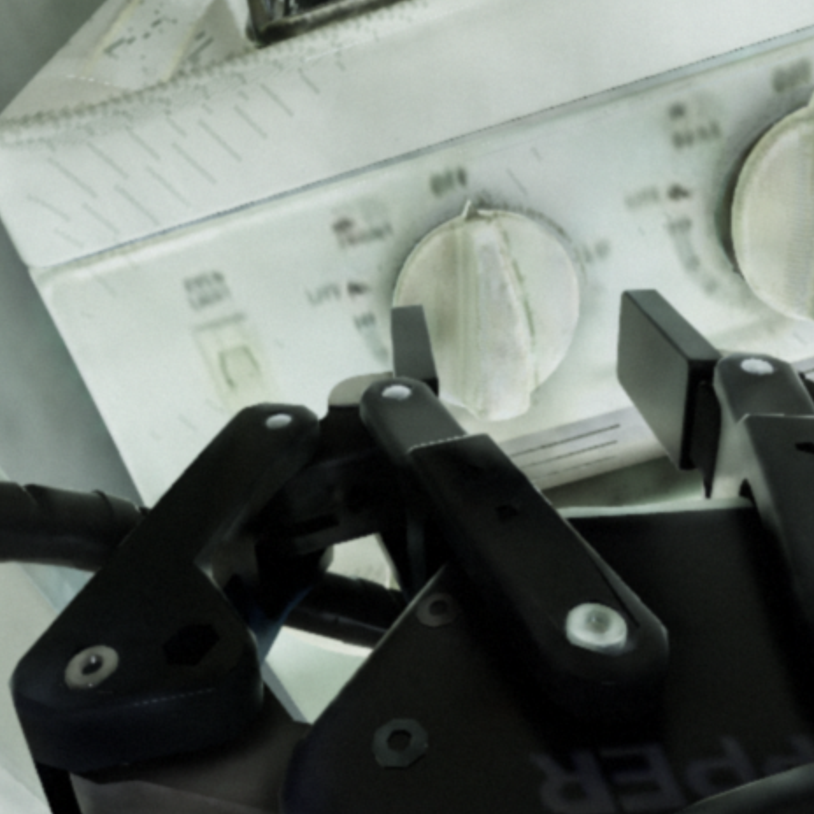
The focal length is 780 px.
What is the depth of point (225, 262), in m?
0.211
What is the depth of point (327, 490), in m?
0.117
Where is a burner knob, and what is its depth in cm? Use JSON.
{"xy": [488, 285], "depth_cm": 18.3}
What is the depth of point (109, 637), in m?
0.079
